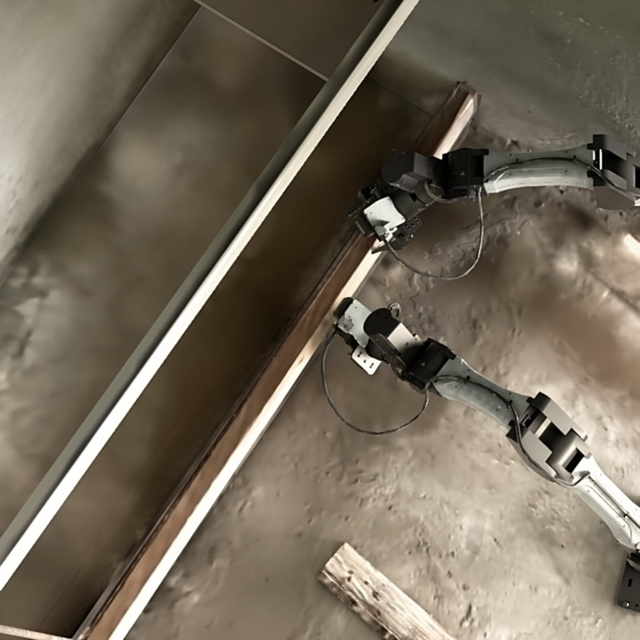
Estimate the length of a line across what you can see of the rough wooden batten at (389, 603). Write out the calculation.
True size ≈ 8.3 cm
Edges: (370, 626), (401, 590)
Size in the image = sqrt((401 - 370)^2 + (626 - 590)^2) = 48 px
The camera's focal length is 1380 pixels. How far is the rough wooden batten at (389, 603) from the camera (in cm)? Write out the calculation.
Distance from the camera = focal length * true size / size in the image = 1380 * 8.3 / 48 = 238.6 cm
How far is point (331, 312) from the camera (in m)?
2.46
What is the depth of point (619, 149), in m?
2.27
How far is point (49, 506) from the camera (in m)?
1.58
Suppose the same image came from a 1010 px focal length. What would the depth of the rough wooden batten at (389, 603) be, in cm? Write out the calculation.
Distance from the camera = focal length * true size / size in the image = 1010 * 8.3 / 48 = 174.6 cm
